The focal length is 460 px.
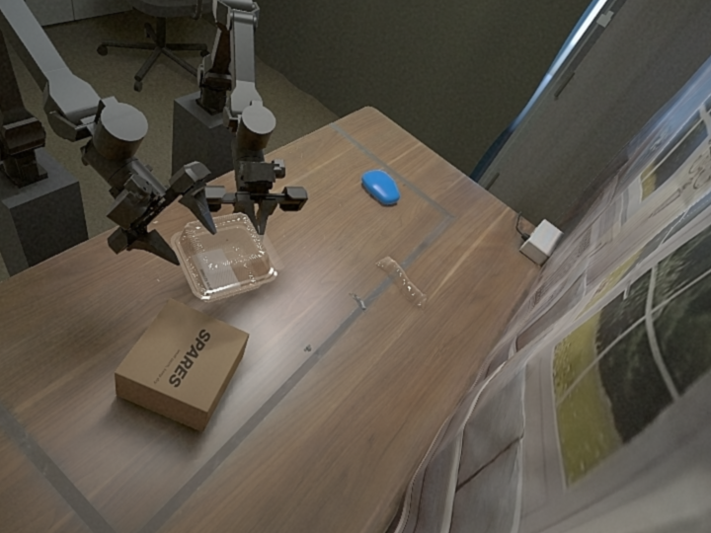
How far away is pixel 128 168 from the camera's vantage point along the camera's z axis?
65.7 centimetres

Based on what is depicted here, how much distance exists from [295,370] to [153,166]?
5.758 ft

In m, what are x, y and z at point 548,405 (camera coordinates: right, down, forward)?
(0.182, 0.130, 0.438)

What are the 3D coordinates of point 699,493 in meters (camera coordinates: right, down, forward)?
(0.180, 0.119, 0.246)

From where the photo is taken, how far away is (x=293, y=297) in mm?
953

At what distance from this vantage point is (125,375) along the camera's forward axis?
0.67 m

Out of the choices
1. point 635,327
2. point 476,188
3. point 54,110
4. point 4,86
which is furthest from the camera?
point 476,188

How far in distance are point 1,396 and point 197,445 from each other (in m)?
0.29

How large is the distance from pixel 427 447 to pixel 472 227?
25.86 inches

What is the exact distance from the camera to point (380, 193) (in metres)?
1.21

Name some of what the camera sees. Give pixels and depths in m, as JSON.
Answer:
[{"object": "white power outlet box", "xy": [534, 251], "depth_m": 1.262}, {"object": "blue case", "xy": [389, 190], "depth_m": 1.227}, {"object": "brown cardboard packing box", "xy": [188, 360], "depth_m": 0.712}, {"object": "clear clamshell container", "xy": [235, 271], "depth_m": 0.696}, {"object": "clear plastic packet", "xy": [388, 265], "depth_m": 1.079}]

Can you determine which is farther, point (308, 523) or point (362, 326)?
point (362, 326)

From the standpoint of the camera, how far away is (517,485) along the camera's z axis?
43.6 cm

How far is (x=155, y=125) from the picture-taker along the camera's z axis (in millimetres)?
2391

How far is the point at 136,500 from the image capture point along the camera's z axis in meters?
0.65

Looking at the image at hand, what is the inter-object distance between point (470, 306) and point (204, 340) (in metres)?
0.63

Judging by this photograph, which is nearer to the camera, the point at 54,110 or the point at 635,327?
the point at 635,327

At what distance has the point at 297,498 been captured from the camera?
724 millimetres
